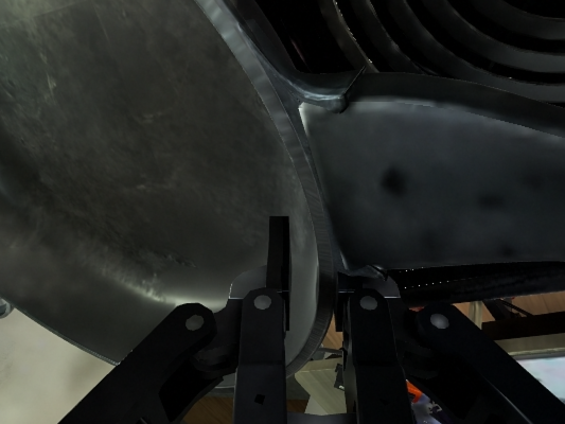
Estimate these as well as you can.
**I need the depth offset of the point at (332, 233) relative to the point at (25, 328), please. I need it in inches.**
Approximately -30.3 in.

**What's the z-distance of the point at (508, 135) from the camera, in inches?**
Around 3.1 in.

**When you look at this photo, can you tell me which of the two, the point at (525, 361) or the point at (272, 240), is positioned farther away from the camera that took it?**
It's the point at (525, 361).

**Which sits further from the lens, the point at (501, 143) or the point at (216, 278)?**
My answer is the point at (216, 278).

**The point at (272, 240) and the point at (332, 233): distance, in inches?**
approx 1.1 in

